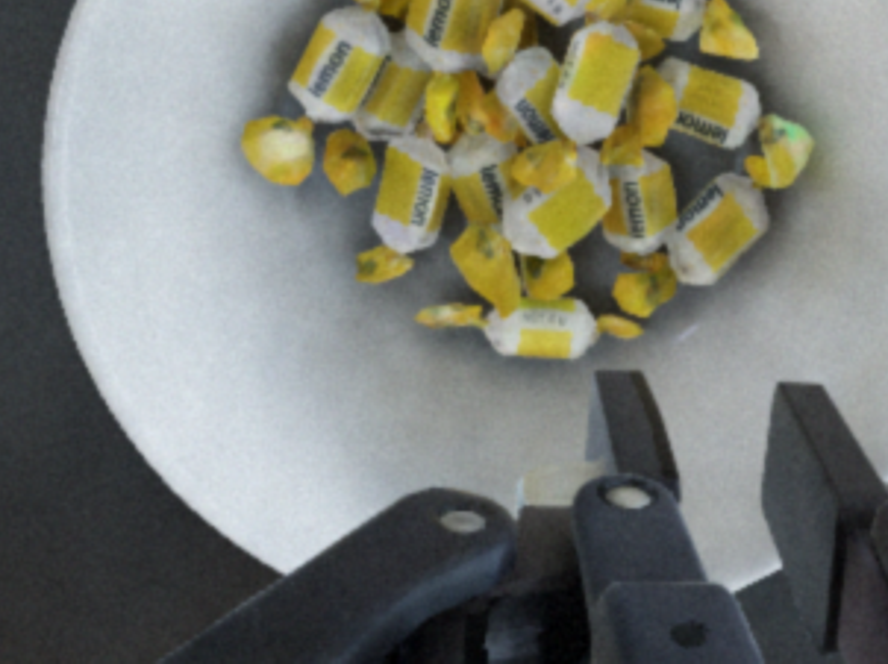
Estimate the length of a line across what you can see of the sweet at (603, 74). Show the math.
Physical span: about 1.5 cm
Edge pixels: (565, 59), (631, 86)
Apparent span = sqrt((631 - 565)^2 + (86 - 59)^2) = 71 px
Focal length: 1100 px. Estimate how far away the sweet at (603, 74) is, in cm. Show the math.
Depth = focal length * physical span / apparent span = 1100 * 1.5 / 71 = 23.2 cm
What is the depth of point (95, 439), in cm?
27.8
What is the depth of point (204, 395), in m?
0.208
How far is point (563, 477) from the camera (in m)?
0.134
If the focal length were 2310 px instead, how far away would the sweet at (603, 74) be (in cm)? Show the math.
Depth = focal length * physical span / apparent span = 2310 * 1.5 / 71 = 48.8 cm
